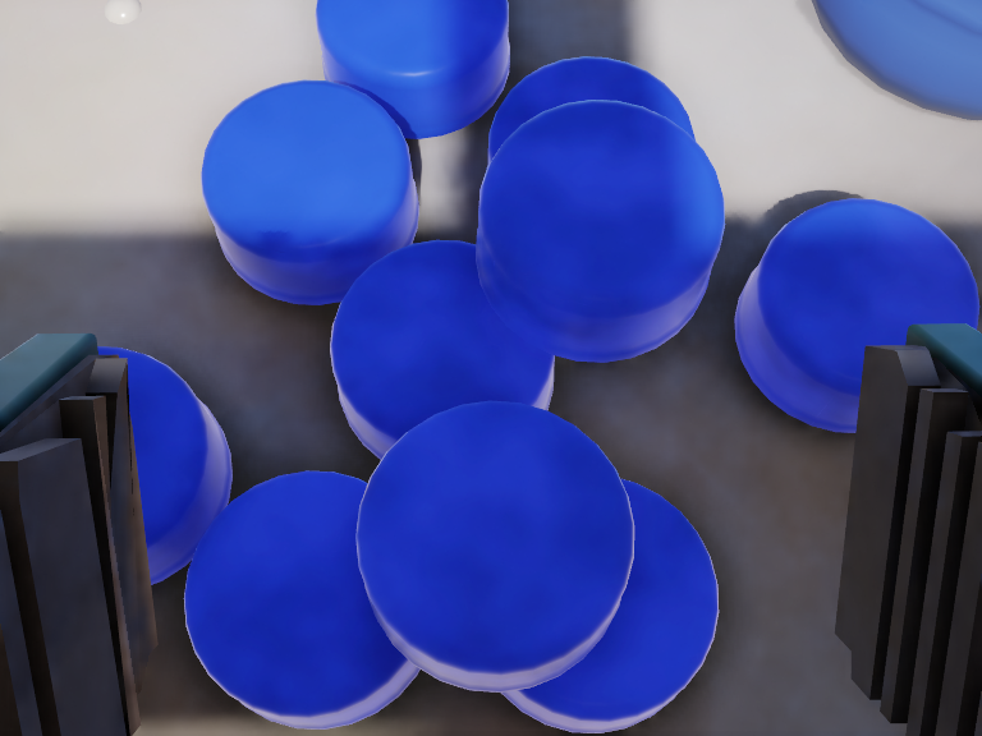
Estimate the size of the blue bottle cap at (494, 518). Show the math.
Actual size ≈ 3.0 cm
Opposite edges: (494, 401), (494, 692)
Size in the image = 692 − 401 = 291 px
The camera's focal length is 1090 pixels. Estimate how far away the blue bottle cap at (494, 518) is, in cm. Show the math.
Distance = focal length × actual size ÷ size in the image = 1090 × 3.0 ÷ 291 = 11.2 cm
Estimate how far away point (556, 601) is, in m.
0.105
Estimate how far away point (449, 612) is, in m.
0.105
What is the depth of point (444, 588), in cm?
10.6
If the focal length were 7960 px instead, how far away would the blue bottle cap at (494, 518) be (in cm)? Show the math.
Distance = focal length × actual size ÷ size in the image = 7960 × 3.0 ÷ 291 = 82.1 cm
